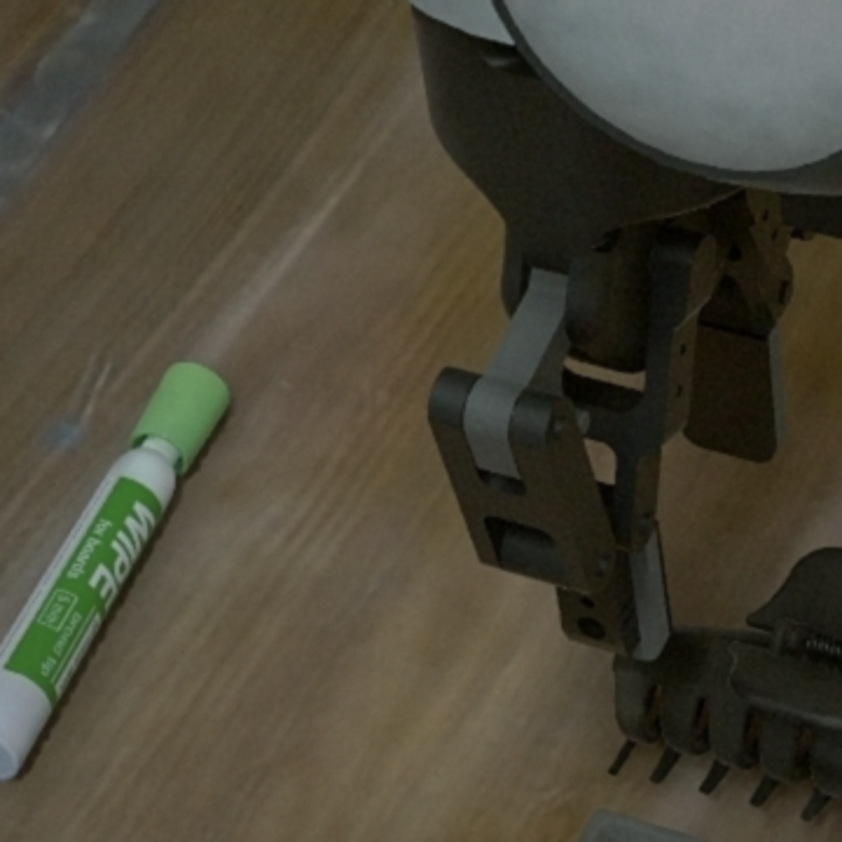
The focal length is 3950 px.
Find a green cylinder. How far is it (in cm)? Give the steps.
Position in the image: (181, 424)
Endpoints: (151, 400), (210, 433)
Size in the image = √((210 - 151)² + (433 - 400)²) = 68 px
True size ≈ 1.6 cm
Distance = focal length × true size / size in the image = 3950 × 1.6 / 68 = 92.9 cm
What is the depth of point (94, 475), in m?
0.960
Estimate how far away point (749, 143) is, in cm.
54.4
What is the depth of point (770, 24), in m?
0.526
